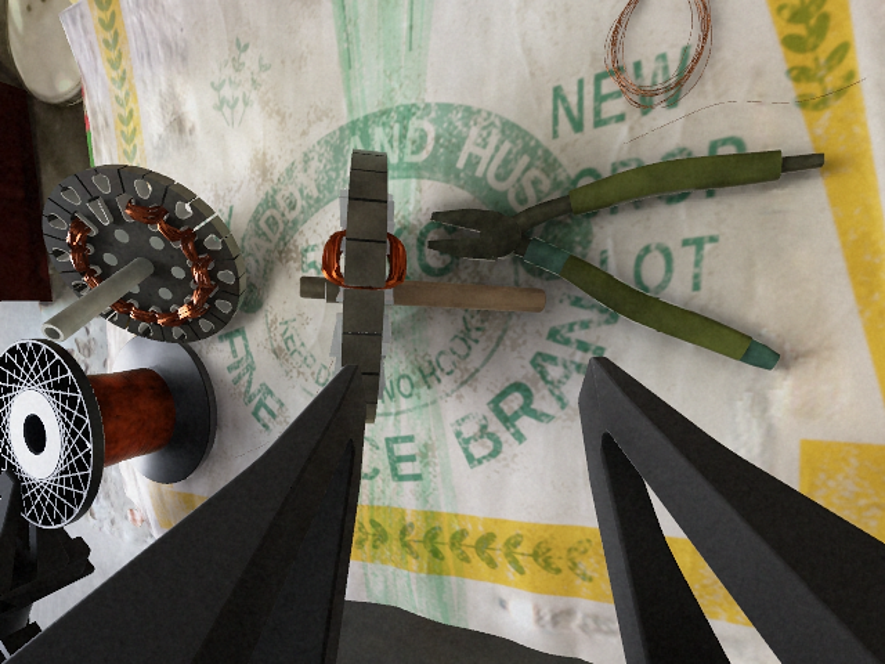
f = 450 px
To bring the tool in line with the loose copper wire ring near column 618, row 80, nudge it right.
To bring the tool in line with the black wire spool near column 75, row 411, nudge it left.
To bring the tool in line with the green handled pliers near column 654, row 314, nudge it right.
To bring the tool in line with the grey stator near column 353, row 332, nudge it left.
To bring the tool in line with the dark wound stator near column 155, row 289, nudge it left.
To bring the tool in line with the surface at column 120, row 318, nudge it left.
